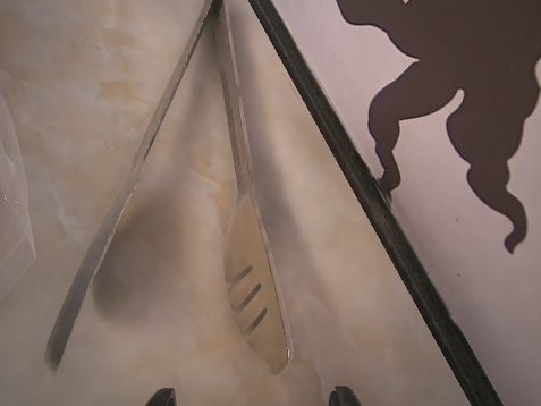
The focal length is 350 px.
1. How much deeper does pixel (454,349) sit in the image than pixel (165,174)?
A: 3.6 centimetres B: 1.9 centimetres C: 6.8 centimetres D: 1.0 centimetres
C
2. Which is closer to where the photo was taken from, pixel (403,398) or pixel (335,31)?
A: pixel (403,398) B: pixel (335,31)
A
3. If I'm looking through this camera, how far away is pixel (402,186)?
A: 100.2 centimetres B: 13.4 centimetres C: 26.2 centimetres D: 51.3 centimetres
C
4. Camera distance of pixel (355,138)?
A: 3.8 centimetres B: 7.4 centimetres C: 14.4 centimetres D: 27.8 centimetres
D
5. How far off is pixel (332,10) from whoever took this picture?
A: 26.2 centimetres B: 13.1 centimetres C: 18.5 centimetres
A
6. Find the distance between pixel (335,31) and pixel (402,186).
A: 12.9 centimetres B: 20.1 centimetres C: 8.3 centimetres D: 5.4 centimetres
A
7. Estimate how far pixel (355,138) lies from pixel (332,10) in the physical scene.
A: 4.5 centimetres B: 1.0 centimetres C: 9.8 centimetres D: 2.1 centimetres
C
